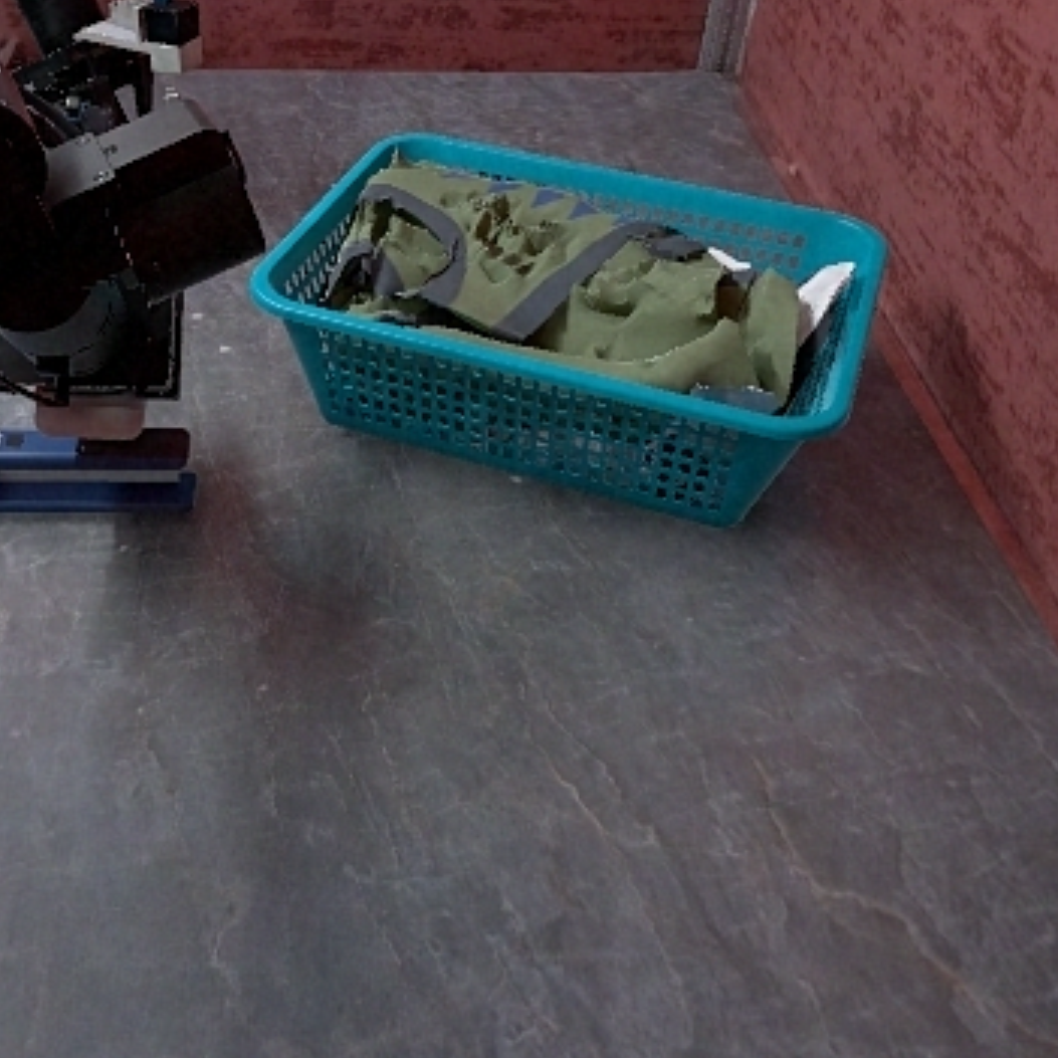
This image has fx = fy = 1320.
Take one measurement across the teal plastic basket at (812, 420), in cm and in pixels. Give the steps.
True size ~ 35.6 cm
Edges: (274, 249), (856, 389)
Size in the image = sqrt((856 - 274)**2 + (389 - 249)**2) = 599 px
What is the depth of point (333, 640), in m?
0.720
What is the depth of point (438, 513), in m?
0.802
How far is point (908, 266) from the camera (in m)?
0.969
